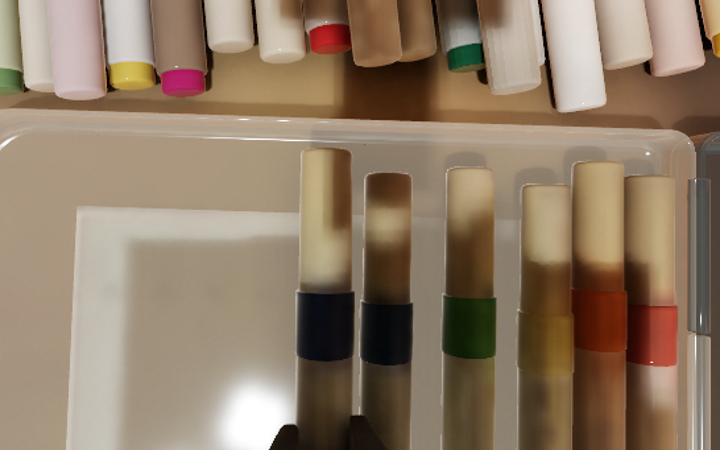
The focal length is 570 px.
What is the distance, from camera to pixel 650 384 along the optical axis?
0.119 metres

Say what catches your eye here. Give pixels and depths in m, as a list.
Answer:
- marker [313, 342]: 0.102 m

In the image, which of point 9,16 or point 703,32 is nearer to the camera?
point 9,16

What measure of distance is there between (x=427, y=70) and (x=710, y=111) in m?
0.063

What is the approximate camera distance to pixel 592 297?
0.118 m

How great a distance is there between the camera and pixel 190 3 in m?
0.112

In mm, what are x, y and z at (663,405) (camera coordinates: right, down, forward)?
(59, 35, 119)

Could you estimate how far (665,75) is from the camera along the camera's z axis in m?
0.129

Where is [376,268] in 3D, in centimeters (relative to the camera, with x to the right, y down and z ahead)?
(0.3, 0.9, 11.5)

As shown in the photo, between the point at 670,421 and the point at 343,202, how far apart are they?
79 mm

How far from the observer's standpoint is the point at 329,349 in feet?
0.333

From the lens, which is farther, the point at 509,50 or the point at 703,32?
the point at 703,32

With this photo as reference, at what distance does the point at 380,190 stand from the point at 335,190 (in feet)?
0.048

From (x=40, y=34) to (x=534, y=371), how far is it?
12.0 centimetres

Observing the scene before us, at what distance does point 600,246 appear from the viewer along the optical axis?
11.8 cm

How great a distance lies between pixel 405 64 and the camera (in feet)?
0.411

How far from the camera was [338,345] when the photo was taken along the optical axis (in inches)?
4.02
